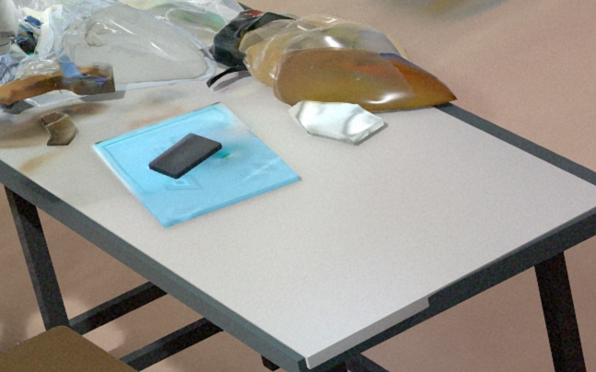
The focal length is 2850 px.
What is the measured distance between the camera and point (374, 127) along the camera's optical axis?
4454 mm

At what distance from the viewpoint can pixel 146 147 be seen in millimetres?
4566

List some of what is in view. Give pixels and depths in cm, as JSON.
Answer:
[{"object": "dark rectangular slab", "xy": [169, 161], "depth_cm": 448.2}, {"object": "clear bag", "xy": [147, 41], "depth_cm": 473.8}, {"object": "light blue flat square", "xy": [247, 160], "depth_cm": 444.9}, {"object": "black bag", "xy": [222, 48], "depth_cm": 474.2}]

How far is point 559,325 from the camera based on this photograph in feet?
13.887

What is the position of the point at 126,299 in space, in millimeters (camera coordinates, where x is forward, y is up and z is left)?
(5338, -213, 321)

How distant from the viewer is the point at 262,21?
473.5 cm

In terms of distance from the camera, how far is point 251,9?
15.735 ft

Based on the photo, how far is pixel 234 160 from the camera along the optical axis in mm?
4458

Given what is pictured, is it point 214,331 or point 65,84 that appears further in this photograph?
point 214,331

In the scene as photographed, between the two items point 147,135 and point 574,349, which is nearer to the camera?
point 574,349

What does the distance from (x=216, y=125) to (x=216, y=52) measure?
8.27 inches

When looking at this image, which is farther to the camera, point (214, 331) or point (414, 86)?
point (214, 331)

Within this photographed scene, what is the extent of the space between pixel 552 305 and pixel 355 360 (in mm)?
804

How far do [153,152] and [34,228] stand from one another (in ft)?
1.536

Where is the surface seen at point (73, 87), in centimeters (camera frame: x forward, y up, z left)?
(476.7, 16.4, 37.6)

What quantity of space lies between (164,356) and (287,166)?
86.5 centimetres

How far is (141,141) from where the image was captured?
4.592 m

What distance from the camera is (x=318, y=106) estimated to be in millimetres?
4553
